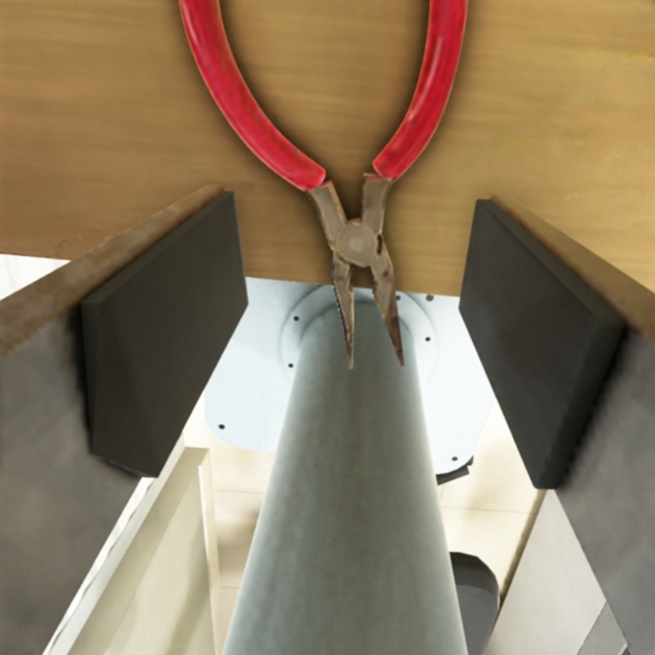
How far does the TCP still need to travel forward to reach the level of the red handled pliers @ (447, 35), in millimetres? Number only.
25
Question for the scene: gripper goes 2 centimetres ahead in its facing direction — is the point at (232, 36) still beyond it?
Yes.
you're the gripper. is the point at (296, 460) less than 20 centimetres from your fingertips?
No.
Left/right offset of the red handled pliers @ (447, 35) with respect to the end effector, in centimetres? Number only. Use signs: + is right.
2.2
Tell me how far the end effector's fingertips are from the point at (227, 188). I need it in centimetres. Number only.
5.3
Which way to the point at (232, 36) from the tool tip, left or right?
left
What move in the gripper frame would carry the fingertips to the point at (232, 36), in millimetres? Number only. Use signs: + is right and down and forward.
[-33, -46, 37]
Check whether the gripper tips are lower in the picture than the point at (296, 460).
No.
